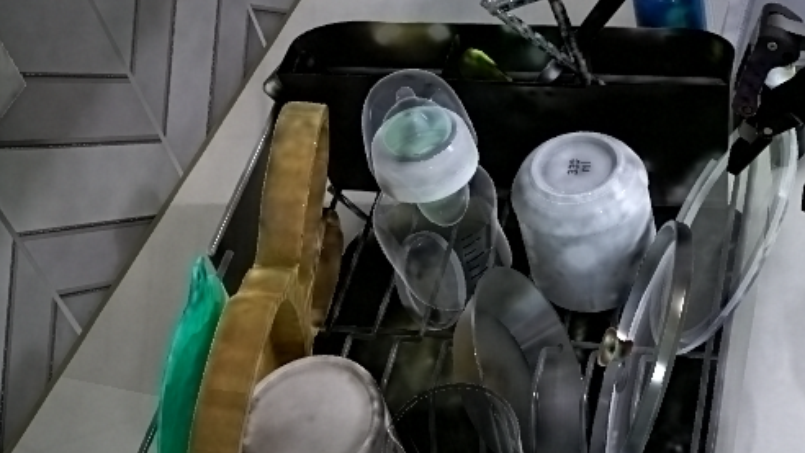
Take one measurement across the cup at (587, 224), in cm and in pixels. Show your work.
Actual span ≈ 11.2 cm
Edges: (565, 134), (609, 308)
Span in pixels = √((609 − 565)² + (308 − 134)²) = 179 px
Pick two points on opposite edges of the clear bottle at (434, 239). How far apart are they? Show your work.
Actual span ≈ 7.0 cm
Edges: (386, 255), (497, 220)
Span in pixels = √((497 − 386)² + (255 − 220)²) = 116 px
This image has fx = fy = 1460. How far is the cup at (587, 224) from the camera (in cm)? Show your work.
Depth = focal length × actual span ÷ span in pixels = 1460 × 11.2 ÷ 179 = 91.4 cm
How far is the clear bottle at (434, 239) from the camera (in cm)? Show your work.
Depth = focal length × actual span ÷ span in pixels = 1460 × 7.0 ÷ 116 = 88.1 cm
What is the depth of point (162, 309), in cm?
104.1
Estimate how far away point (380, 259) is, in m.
1.033
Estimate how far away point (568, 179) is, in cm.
86.5
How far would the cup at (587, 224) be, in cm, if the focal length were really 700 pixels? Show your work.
Depth = focal length × actual span ÷ span in pixels = 700 × 11.2 ÷ 179 = 43.8 cm
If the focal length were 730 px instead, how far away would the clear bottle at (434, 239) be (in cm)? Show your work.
Depth = focal length × actual span ÷ span in pixels = 730 × 7.0 ÷ 116 = 44.1 cm
